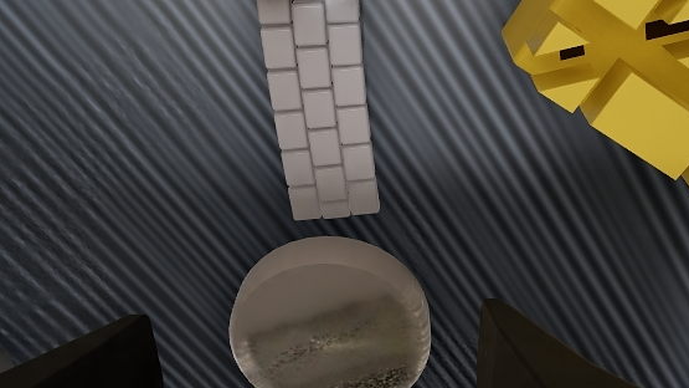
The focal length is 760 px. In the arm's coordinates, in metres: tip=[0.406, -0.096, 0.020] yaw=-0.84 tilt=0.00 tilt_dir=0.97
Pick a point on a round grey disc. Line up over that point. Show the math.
Round grey disc: at (323, 321)
Going straight down, the gripper lands at: (319, 323)
Offset right in the picture ≈ 0.001 m
Offset up in the picture ≈ -0.001 m
Picture right, in the arm's axes = (cos(yaw), sin(yaw)) = (cos(-0.84), sin(-0.84)) = (0.667, -0.745)
Picture up, in the arm's axes = (-sin(yaw), cos(yaw)) = (0.745, 0.667)
Move = offset right * picture right + offset up * picture up = 0.001 * (0.667, -0.745) + (-0.001) * (0.745, 0.667) = (0.000, -0.001) m
Goal = tip + move = (0.406, -0.096) + (0.000, -0.001) = (0.406, -0.097) m
Length of the move = sqrt(0.000^2 + (-0.001)^2) = 0.001 m
Already lined up (within 0.02 m)? 0.001 < 0.02, so yes
